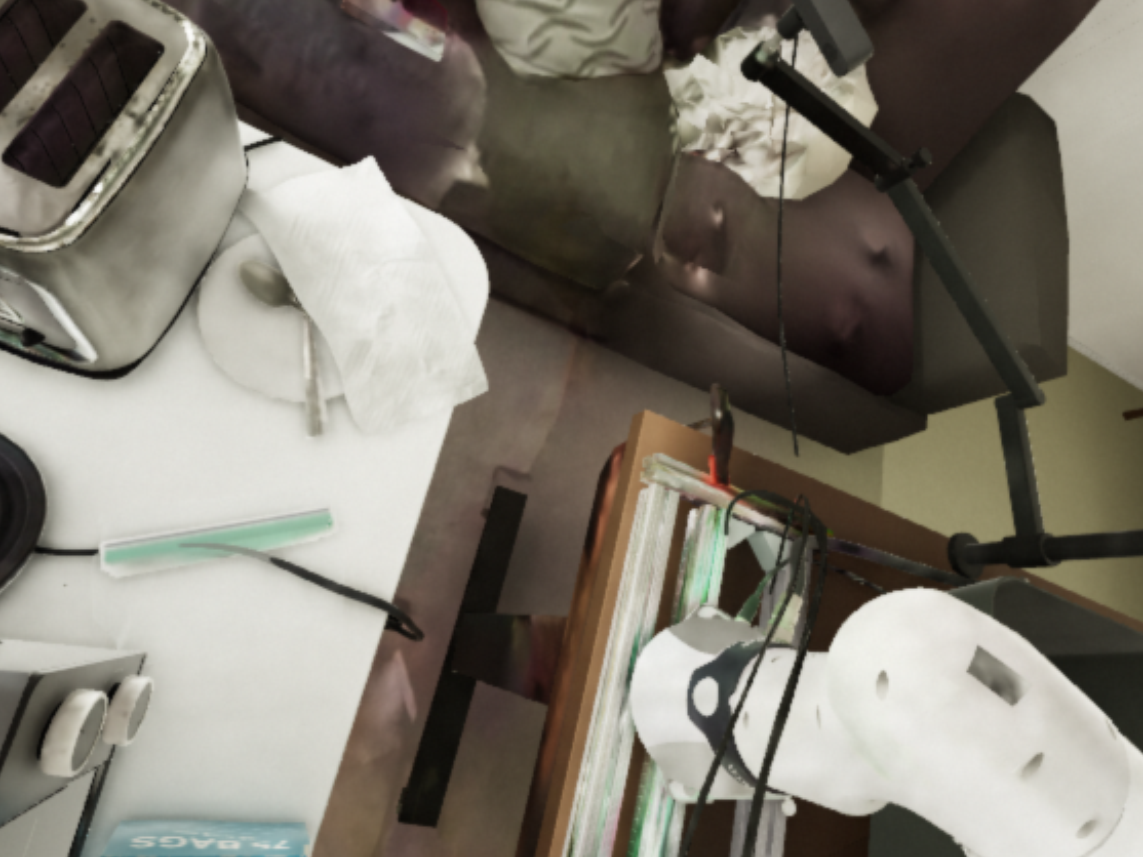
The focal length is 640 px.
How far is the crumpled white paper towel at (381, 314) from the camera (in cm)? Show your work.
Physical size ≈ 27.0 cm
Opposite edges: (306, 176), (434, 412)
Size in the image = sqrt((434 - 306)^2 + (412 - 176)^2) = 268 px
Depth = focal length * physical size / size in the image = 640 * 27.0 / 268 = 64.5 cm
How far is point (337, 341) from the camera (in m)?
0.586
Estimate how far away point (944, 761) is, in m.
0.320
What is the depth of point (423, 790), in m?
1.143
